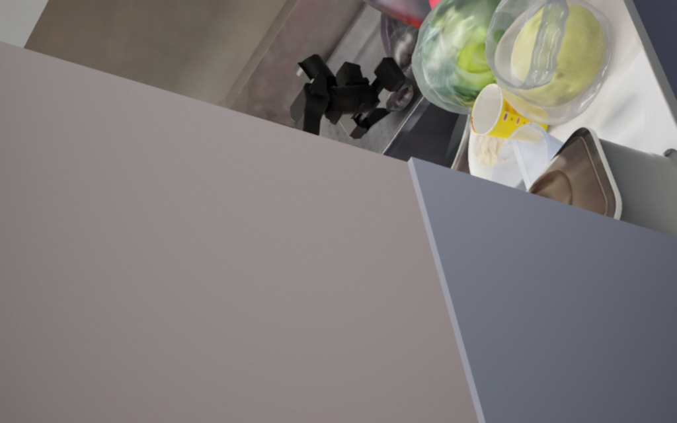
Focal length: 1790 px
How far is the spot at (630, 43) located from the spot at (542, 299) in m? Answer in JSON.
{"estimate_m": 0.79}
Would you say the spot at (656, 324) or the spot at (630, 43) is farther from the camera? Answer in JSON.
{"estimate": "spot at (630, 43)"}
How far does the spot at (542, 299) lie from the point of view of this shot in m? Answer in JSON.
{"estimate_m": 2.13}
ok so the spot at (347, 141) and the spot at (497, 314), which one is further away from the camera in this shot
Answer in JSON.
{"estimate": "spot at (347, 141)"}
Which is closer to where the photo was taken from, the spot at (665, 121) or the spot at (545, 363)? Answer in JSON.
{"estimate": "spot at (545, 363)"}
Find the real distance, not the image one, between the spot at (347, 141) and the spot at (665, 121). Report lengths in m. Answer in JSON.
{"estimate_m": 1.25}
